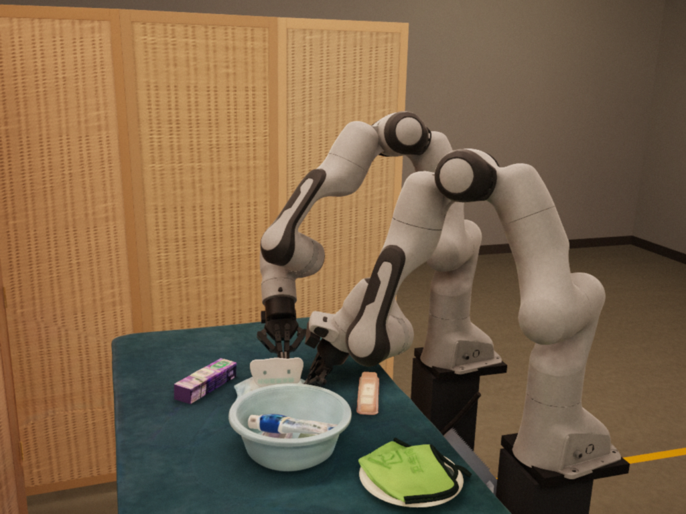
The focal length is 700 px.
[request] Estimate how far pixel (x=165, y=260) lies from the white plate located at (x=368, y=486) in the physical scene. Use cm. Return JSON.
[reply] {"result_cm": 134}
[request] how much further is pixel (x=70, y=442) than pixel (x=524, y=304) from the cam
Use cm. Return JSON.
[reply] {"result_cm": 115}
[request] How far is the white plate located at (x=368, y=486) from where the picture was taken? Use cm. Return JSON.
[reply] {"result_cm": 135}
[request] Compute the depth of the green towel located at (x=415, y=470) in camera coordinates. Use cm. Return JSON.
[reply] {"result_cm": 141}
[request] Judge whether the pink cutlery case located at (x=371, y=378) lies more than 100 cm away from the camera. Return JSON.
[reply] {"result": true}
[request] please estimate depth for the purple toothpaste box located at (x=197, y=389)
Use cm. Return JSON.
[reply] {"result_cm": 170}
